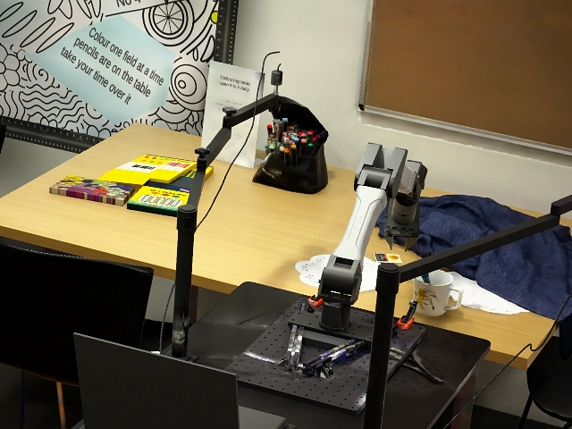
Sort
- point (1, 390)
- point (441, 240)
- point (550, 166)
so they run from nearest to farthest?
point (441, 240)
point (550, 166)
point (1, 390)

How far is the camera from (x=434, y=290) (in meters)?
4.231

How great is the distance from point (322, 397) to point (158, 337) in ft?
3.632

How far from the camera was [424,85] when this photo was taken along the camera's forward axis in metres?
5.021

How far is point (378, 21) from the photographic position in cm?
501.9

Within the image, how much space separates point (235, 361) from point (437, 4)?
5.019ft

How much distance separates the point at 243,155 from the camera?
511.3cm

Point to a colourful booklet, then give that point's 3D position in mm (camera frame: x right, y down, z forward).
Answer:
(111,191), at (-465, -61, 4810)

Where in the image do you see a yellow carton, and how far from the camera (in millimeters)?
[138, 170], 4960 millimeters

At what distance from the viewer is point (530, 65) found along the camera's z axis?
4.877 metres

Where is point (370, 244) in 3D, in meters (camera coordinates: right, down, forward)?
(0.218, 0.077, 4.660)

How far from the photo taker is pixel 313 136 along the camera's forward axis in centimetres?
498.8

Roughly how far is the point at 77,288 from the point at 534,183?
139.6 centimetres

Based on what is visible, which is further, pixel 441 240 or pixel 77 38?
pixel 77 38

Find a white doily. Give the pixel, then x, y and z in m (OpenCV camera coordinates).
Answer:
(493, 304), at (0.502, 0.217, 4.365)

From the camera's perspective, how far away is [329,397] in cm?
367.8

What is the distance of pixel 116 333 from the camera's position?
434.9 cm

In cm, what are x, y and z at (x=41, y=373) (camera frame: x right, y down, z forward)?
(-60.5, 39.2, 446.9)

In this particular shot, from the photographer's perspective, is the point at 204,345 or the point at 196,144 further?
the point at 196,144

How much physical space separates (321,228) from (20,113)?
1.317 meters
